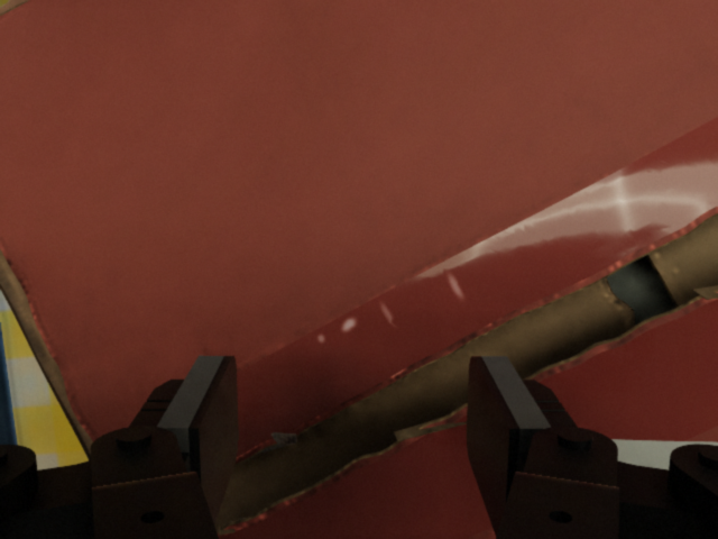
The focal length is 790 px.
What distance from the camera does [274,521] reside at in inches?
7.97

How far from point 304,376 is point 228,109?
2.98 inches

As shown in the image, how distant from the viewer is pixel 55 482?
11.3 centimetres

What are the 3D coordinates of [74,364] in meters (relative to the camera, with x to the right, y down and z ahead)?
(-0.082, 0.027, 0.228)

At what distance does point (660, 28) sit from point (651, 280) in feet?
0.229

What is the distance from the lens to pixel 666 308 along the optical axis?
0.223 meters

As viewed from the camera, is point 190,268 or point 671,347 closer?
point 671,347

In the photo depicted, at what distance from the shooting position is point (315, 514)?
0.201 metres

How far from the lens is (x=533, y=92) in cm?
19.8

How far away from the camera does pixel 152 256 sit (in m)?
0.221

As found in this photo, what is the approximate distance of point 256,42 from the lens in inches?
8.55

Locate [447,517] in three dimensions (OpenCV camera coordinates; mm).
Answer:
(22, 61, 197)

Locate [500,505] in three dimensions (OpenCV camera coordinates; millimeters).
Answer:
(23, 38, 128)

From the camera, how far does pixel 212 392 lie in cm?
13.5

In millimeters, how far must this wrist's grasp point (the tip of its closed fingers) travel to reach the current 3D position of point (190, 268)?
81

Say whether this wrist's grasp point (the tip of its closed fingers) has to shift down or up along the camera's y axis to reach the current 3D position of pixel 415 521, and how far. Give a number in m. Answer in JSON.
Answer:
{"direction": "down", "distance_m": 0.035}

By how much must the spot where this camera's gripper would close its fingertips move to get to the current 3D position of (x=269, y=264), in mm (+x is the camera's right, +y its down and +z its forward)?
(-23, -29, 55)

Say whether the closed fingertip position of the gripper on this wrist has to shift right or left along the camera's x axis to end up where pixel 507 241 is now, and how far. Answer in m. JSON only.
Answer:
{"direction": "right", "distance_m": 0.038}

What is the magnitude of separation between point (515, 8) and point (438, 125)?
1.38 inches

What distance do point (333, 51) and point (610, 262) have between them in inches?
3.55

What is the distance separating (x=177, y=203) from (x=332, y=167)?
0.046 meters

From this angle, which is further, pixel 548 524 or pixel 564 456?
pixel 564 456

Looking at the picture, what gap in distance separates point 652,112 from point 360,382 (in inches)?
3.89

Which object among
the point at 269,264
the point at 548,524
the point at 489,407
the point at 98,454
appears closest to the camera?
the point at 548,524

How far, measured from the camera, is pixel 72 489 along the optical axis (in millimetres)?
111

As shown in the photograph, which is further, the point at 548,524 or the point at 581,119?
the point at 581,119

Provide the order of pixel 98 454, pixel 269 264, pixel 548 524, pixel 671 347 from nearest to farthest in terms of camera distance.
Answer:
1. pixel 548 524
2. pixel 98 454
3. pixel 671 347
4. pixel 269 264
